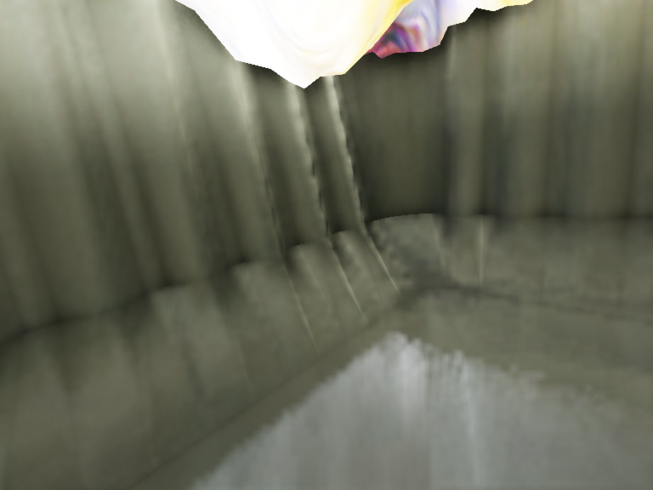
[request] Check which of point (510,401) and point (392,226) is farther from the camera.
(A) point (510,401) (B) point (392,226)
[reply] B
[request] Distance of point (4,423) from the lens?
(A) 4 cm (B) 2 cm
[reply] B
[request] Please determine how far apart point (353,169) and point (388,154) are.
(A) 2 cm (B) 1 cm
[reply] B
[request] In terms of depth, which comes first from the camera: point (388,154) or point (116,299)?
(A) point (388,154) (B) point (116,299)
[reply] B
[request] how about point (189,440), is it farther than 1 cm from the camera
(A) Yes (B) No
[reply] A
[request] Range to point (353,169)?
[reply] 6 cm.
